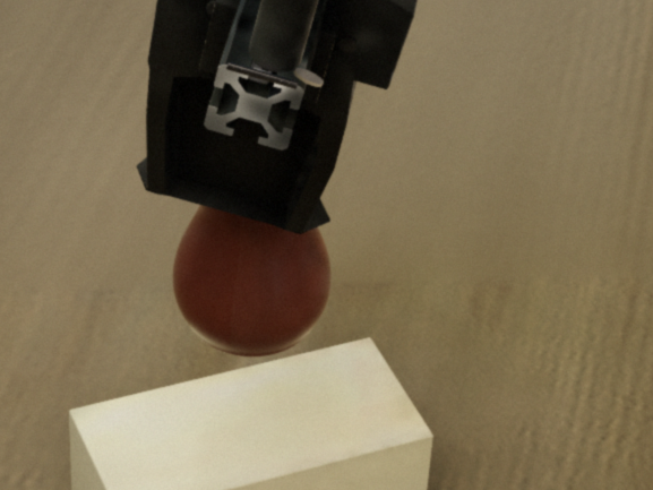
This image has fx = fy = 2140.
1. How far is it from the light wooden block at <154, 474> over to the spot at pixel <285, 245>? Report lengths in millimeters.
Close to 68 mm.
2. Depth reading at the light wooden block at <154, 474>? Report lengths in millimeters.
Approximately 381 mm.
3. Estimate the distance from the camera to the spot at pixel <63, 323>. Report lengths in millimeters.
Approximately 457 mm.
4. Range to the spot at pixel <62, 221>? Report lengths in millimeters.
484 mm or so.
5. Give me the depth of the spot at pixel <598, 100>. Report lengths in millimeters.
Looks like 531 mm.
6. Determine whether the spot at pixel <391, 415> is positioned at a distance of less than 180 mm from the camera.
No
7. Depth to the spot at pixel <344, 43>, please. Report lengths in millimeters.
275 mm or so.
